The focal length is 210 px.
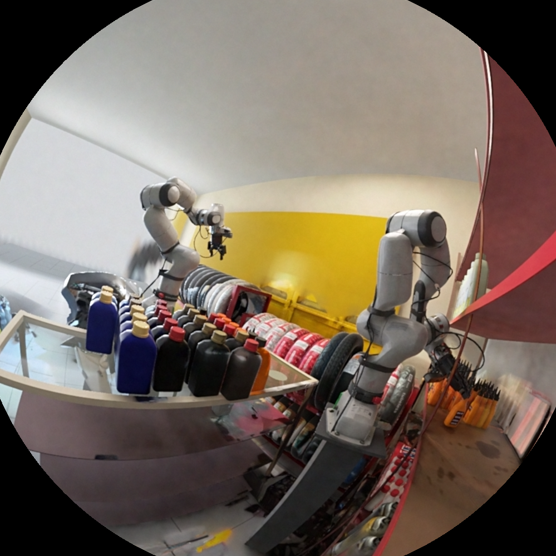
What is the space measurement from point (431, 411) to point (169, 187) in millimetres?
1349

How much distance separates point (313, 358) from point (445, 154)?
200.5 cm

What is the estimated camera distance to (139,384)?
0.409 m

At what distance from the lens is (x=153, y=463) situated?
2.000 feet

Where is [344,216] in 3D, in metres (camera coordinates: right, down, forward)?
(0.689, -0.637, 2.052)

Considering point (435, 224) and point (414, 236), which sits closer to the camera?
point (435, 224)

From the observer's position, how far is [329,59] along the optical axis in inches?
33.10

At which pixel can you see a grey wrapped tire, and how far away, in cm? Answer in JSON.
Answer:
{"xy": [407, 379], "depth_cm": 90.8}

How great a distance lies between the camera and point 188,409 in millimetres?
780

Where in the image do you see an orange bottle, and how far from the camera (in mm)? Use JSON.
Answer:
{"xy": [459, 409], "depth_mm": 410}

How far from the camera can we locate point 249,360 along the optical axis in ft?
1.952

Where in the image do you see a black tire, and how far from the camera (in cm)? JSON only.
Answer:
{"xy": [357, 341], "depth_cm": 121.9}

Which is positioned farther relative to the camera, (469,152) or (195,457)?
(469,152)

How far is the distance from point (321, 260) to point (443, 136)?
1681 mm

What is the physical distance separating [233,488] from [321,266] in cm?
207.5

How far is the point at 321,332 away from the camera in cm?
189.9

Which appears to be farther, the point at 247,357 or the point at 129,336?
the point at 247,357

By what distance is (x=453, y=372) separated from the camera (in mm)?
397

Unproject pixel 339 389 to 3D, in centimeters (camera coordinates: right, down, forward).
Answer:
(34.6, 63.6, 104.5)

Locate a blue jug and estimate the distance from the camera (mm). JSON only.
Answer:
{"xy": [134, 377], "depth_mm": 397}

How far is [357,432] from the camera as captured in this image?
44.7 cm

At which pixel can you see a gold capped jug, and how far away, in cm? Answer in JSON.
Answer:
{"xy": [207, 366], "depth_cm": 53.2}
